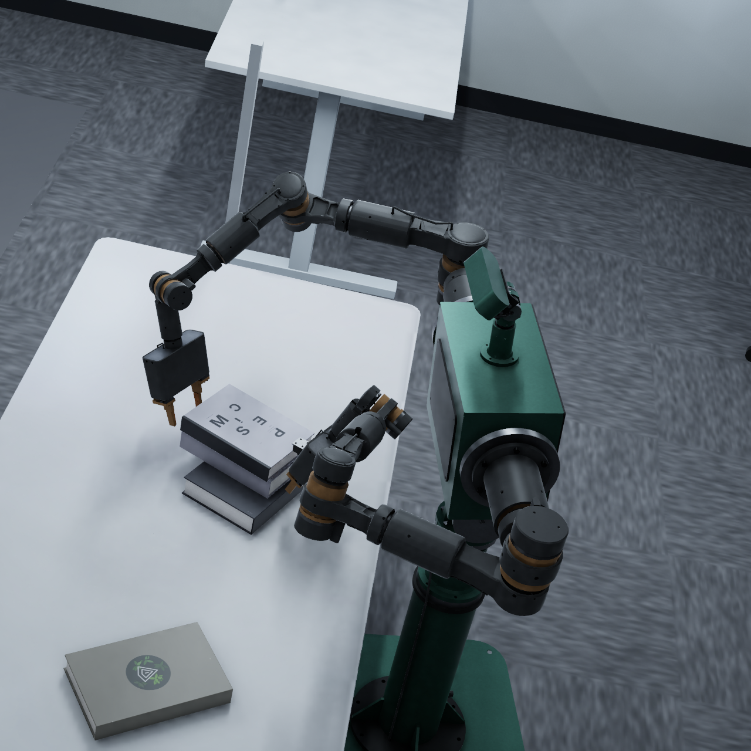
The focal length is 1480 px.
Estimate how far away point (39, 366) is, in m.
3.144
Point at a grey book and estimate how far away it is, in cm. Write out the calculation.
Pixel: (178, 677)
Endpoints: (76, 698), (217, 659)
Size in pixels = √((217 − 76)² + (698 − 659)²) = 146 px
Real size ≈ 24.4 cm
Depth = focal length × real size ÷ size in pixels = 1480 × 24.4 ÷ 146 = 247.3 cm
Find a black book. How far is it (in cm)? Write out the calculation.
Pixel: (234, 503)
Endpoints: (184, 489), (280, 509)
Size in pixels = √((280 − 184)² + (509 − 489)²) = 98 px
Real size ≈ 19.2 cm
Depth = focal length × real size ÷ size in pixels = 1480 × 19.2 ÷ 98 = 290.0 cm
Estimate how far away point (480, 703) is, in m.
3.235
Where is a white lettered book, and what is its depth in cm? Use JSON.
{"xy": [261, 449], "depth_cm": 287.0}
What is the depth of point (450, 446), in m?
2.534
